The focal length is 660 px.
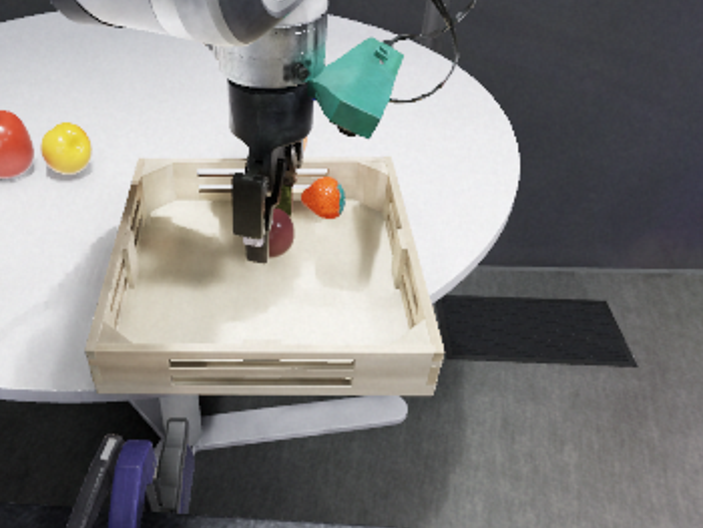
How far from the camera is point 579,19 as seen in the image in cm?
152.4

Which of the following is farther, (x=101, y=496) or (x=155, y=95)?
(x=155, y=95)

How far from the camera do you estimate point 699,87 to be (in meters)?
1.642

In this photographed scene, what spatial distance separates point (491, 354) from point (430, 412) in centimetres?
25.2

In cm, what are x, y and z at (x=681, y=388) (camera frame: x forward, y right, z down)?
(163.0, 74.5, 29.5)

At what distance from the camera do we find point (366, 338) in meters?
0.597

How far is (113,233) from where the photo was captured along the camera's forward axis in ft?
2.280

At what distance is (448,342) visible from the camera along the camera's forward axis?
1.675m

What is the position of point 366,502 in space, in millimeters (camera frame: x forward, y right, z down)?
(1291, 29, 478)

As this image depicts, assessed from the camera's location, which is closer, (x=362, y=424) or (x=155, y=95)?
(x=155, y=95)

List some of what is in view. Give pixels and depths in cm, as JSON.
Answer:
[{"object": "wooden crate", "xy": [219, 322], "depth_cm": 59.5}, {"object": "yellow orange fruit", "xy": [73, 153], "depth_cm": 75.2}]

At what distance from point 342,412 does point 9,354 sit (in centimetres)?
96.8

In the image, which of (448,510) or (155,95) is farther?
(448,510)

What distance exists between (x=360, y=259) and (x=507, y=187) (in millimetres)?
235

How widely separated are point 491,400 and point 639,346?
43.9cm

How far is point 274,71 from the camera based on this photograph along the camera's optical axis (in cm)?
52.3

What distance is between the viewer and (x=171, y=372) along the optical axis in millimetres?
508

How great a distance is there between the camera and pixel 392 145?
891mm
